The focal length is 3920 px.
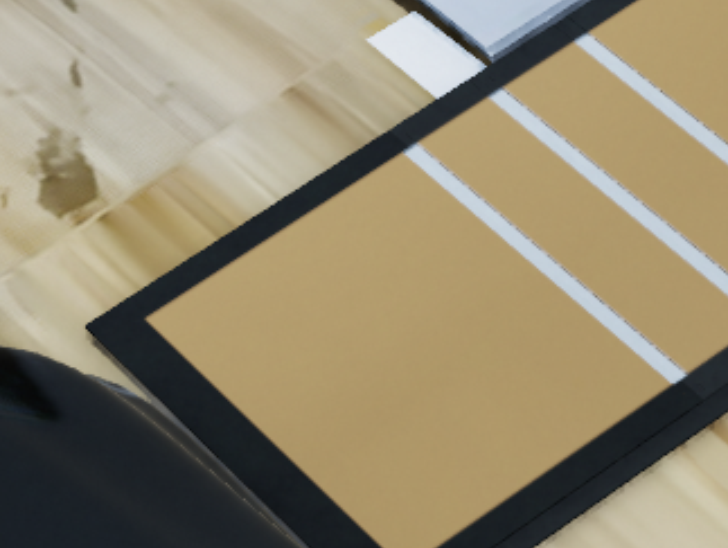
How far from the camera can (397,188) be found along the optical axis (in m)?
1.83

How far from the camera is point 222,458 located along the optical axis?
1734mm

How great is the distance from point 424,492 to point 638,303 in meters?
0.14

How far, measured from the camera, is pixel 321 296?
1791mm

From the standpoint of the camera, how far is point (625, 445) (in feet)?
5.62

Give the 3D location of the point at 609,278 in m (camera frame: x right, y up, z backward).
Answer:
(0.111, -0.002, -1.778)

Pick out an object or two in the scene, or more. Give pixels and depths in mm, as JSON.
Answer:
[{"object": "cover", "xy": [629, 222], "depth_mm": 1800}]

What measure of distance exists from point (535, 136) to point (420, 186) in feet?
0.20

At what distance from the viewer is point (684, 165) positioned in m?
1.82

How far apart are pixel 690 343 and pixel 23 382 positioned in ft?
0.97

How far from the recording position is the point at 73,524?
1.60 meters

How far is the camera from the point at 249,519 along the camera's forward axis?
1.64 m

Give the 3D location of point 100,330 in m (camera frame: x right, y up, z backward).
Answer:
(-0.120, -0.026, -1.792)

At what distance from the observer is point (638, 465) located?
1708 millimetres
